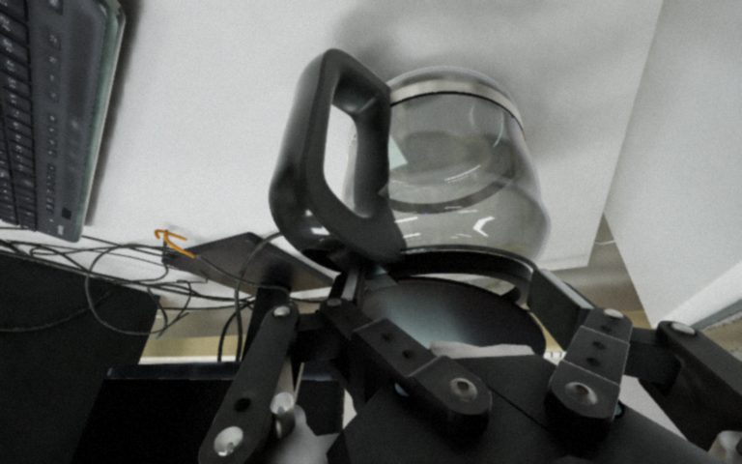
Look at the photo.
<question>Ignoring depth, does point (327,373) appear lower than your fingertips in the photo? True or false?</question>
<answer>True.</answer>
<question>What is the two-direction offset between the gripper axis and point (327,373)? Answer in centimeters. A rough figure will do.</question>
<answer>Translate 10 centimetres to the left and 20 centimetres down.</answer>
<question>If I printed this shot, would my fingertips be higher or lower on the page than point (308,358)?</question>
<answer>In the shot, the fingertips appear higher than point (308,358).</answer>
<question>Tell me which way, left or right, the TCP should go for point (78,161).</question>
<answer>Pretty sure it's left.</answer>
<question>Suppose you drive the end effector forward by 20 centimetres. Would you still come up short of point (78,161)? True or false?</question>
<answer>false</answer>
